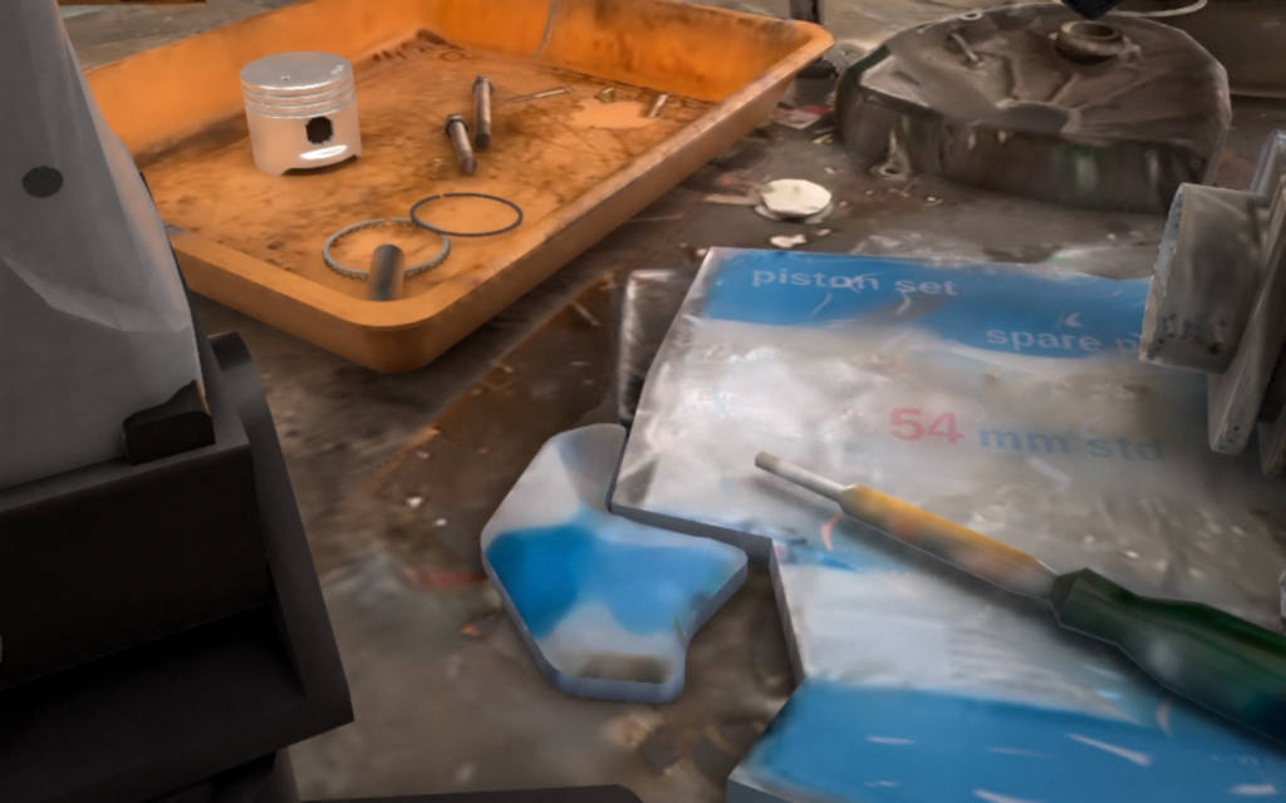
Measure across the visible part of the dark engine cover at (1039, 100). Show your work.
Actual size ≈ 19.5 cm
Endpoints: (844, 67), (1228, 133)
Size in the image = √((1228 - 844)² + (133 - 67)²) = 390 px
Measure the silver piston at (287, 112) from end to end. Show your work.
Actual size ≈ 5.3 cm
Endpoints: (247, 119), (355, 101)
Size in the image = √((355 - 247)² + (119 - 101)²) = 109 px
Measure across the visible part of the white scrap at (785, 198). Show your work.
Actual size ≈ 3.3 cm
Endpoints: (761, 198), (830, 198)
Size in the image = 830 - 761 = 69 px
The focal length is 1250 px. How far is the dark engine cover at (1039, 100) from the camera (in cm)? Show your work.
Depth = focal length × actual size / size in the image = 1250 × 19.5 / 390 = 62.5 cm
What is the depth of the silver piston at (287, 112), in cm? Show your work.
Depth = focal length × actual size / size in the image = 1250 × 5.3 / 109 = 60.8 cm
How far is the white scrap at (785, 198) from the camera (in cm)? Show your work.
Depth = focal length × actual size / size in the image = 1250 × 3.3 / 69 = 59.8 cm
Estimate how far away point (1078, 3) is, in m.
0.421
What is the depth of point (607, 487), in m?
0.410
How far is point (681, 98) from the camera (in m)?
0.718
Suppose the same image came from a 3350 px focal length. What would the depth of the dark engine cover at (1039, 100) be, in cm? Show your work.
Depth = focal length × actual size / size in the image = 3350 × 19.5 / 390 = 167.5 cm
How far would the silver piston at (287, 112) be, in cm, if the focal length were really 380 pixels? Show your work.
Depth = focal length × actual size / size in the image = 380 × 5.3 / 109 = 18.5 cm
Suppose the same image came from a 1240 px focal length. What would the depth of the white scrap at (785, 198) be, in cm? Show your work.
Depth = focal length × actual size / size in the image = 1240 × 3.3 / 69 = 59.3 cm
